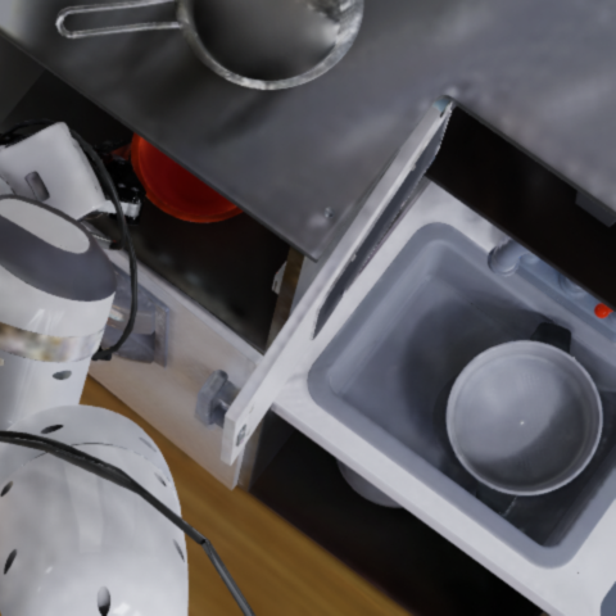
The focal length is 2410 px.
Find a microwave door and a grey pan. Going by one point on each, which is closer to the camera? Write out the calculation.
Microwave door: pixel (350, 250), depth ≈ 159.9 cm
Grey pan: pixel (524, 420), depth ≈ 198.7 cm
Compare the depths: 159.9 < 198.7
Answer: microwave door
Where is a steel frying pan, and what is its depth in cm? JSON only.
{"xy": [259, 49], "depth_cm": 161.0}
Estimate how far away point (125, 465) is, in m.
1.296
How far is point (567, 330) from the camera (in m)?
1.936
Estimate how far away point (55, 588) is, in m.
1.229
